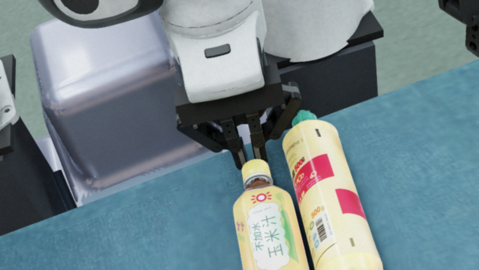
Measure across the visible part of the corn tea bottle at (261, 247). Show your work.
Real size ≈ 5.9 cm
Edges: (240, 251), (302, 241)
Apparent size = √((302 − 240)² + (251 − 241)²) = 63 px
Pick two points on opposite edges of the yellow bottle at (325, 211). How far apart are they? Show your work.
Real size ≈ 5.8 cm
Edges: (302, 220), (360, 200)
Apparent size = √((360 − 302)² + (220 − 200)²) = 61 px
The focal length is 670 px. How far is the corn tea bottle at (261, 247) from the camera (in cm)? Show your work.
Depth = focal length × real size / apparent size = 670 × 5.9 / 63 = 62.7 cm
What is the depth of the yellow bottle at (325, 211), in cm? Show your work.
Depth = focal length × real size / apparent size = 670 × 5.8 / 61 = 63.7 cm
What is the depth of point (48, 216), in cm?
98.7
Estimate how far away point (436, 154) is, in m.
0.704
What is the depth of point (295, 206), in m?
0.702
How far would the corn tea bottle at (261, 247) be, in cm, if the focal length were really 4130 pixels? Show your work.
Depth = focal length × real size / apparent size = 4130 × 5.9 / 63 = 386.8 cm
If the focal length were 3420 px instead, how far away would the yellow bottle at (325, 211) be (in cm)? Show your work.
Depth = focal length × real size / apparent size = 3420 × 5.8 / 61 = 325.2 cm
